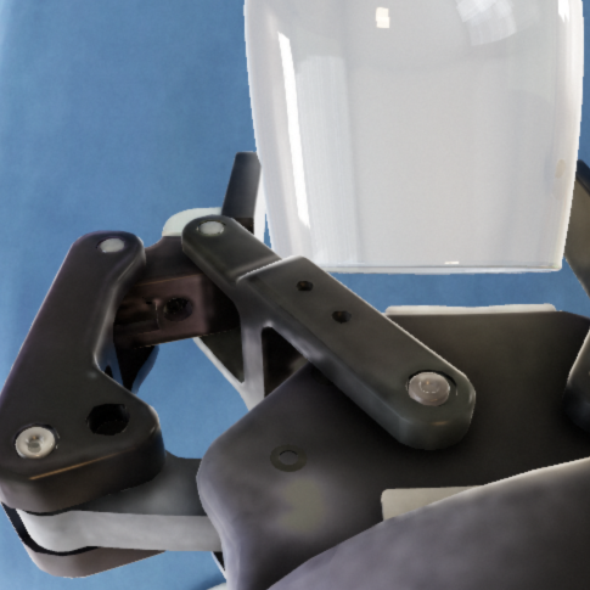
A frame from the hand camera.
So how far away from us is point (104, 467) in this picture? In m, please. Its depth is about 0.074 m.
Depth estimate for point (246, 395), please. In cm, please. Close to 11.6 cm.
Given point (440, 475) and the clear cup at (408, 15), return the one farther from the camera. The clear cup at (408, 15) is deeper.
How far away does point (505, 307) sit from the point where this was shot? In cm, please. Estimated at 10.2 cm.
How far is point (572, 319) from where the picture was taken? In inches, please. Close to 3.9 in.
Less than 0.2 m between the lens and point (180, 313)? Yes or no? yes
